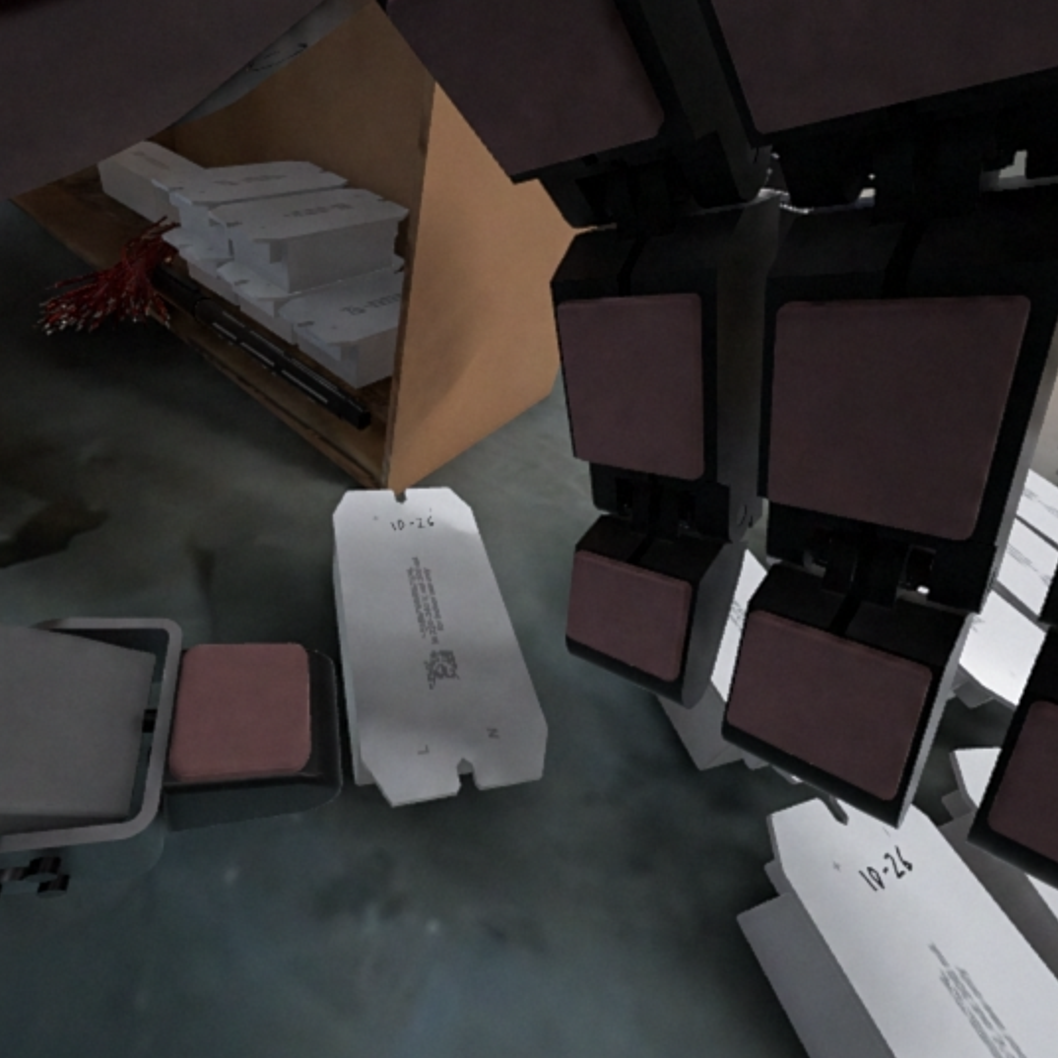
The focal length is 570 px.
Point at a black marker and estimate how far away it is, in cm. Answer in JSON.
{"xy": [284, 359], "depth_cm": 22.4}
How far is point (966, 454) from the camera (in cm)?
6.6
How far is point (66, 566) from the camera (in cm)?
15.8
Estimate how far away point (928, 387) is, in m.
0.066
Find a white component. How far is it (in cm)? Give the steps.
Location: (463, 688)
Edges: (341, 652), (513, 632)
Size in pixels = √((513 − 341)² + (652 − 632)²) = 173 px
True size ≈ 4.1 cm
Distance from the camera = focal length × true size ÷ size in pixels = 570 × 4.1 ÷ 173 = 13.5 cm
